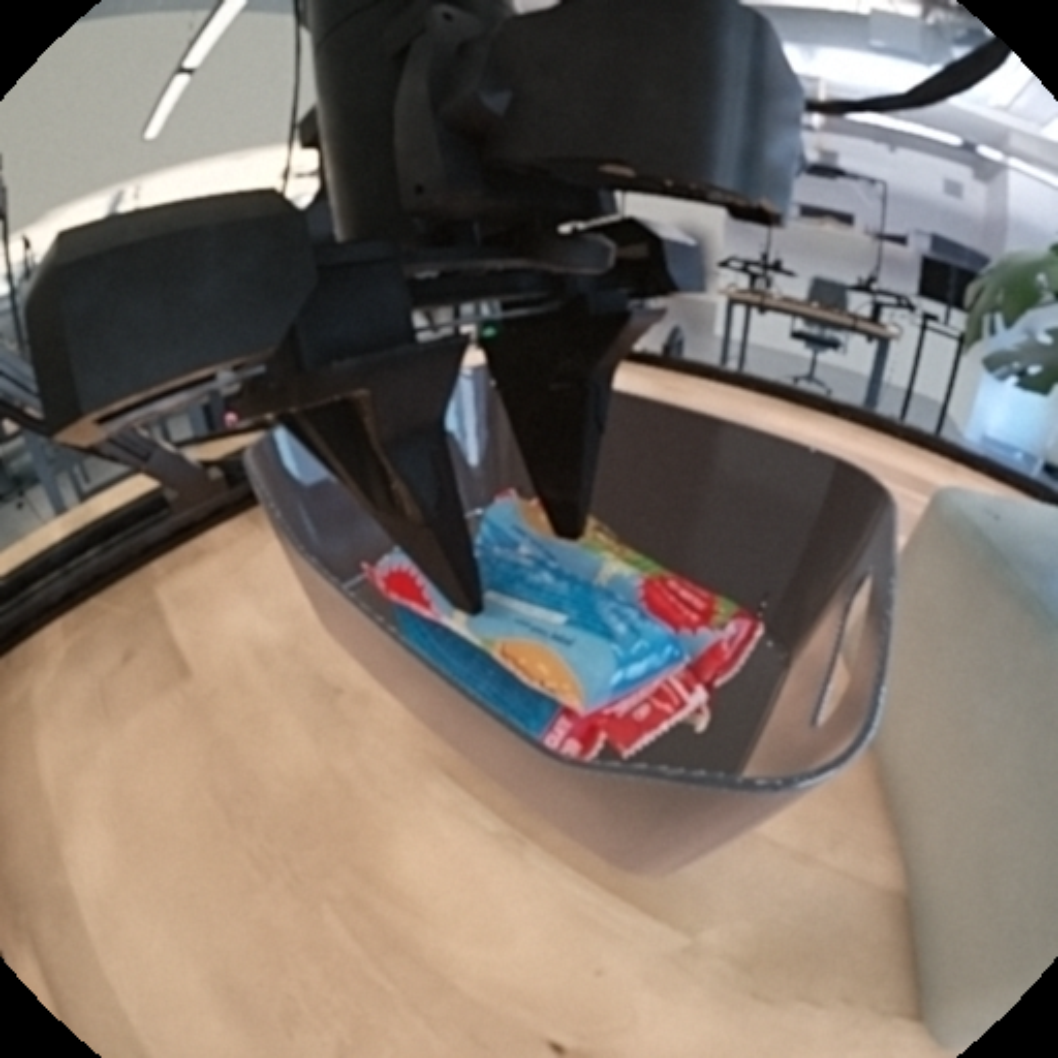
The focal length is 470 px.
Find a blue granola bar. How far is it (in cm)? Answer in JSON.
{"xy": [592, 654], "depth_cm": 10.3}
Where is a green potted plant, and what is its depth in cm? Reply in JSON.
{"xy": [1009, 304], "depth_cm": 6.1}
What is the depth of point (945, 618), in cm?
10.8
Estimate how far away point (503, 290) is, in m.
0.112
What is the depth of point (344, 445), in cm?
10.1
